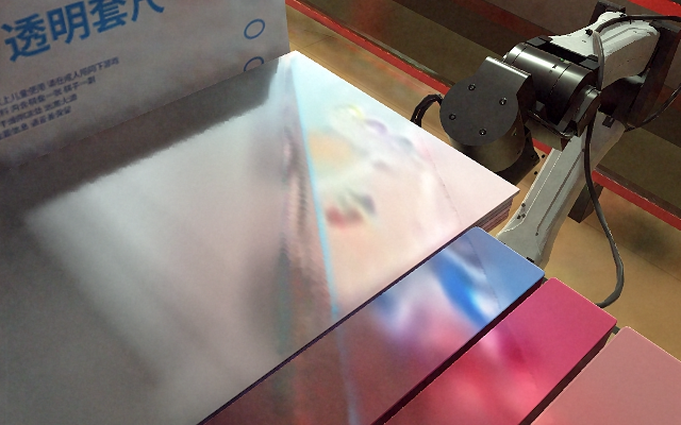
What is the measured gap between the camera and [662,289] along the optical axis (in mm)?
1010

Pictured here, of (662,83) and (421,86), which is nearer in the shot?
(662,83)

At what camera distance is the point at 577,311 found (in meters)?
0.324

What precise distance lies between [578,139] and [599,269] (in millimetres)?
321

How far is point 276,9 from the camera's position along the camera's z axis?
0.475 m

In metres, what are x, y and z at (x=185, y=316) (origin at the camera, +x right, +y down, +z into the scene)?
(-0.071, 0.048, 0.315)

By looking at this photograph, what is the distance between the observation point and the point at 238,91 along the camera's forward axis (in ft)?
1.478

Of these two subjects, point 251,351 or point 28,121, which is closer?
point 251,351

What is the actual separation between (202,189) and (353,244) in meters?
0.091

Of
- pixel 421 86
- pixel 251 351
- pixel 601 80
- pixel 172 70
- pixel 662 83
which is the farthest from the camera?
pixel 421 86

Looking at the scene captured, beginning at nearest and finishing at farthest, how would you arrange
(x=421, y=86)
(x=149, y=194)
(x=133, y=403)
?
(x=133, y=403), (x=149, y=194), (x=421, y=86)

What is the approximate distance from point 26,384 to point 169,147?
16.5 centimetres

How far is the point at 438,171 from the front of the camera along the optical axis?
403mm

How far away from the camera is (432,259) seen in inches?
13.54

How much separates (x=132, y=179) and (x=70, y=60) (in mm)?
76

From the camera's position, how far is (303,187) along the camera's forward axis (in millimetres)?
386

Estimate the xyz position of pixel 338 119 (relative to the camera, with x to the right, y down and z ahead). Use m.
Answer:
(-0.001, -0.059, 0.435)

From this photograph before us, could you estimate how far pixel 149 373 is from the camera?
29.2 centimetres

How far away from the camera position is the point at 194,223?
35.9cm

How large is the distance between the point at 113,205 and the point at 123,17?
11.2cm

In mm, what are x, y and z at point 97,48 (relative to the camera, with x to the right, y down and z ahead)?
(-139, -94, 393)

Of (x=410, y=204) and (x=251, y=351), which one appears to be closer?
(x=251, y=351)

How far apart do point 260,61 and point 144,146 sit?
0.422ft
